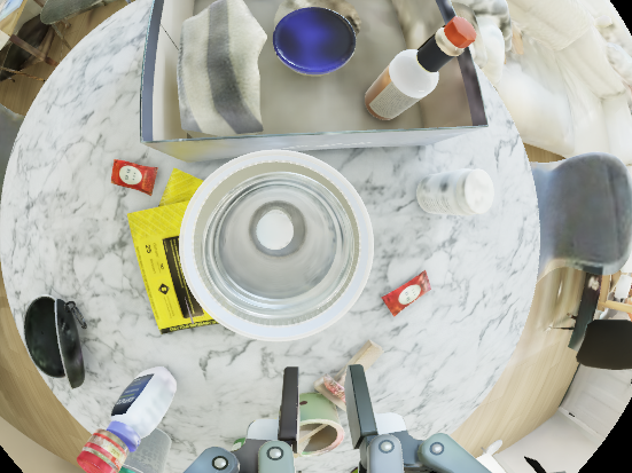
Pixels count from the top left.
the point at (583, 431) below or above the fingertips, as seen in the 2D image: below
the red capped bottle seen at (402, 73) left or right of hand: right
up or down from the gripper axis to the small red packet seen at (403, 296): down
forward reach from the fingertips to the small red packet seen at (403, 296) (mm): 179
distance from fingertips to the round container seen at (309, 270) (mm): 114
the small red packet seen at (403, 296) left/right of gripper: right
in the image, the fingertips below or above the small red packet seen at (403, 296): below
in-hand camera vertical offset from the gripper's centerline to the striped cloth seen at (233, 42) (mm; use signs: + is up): +186
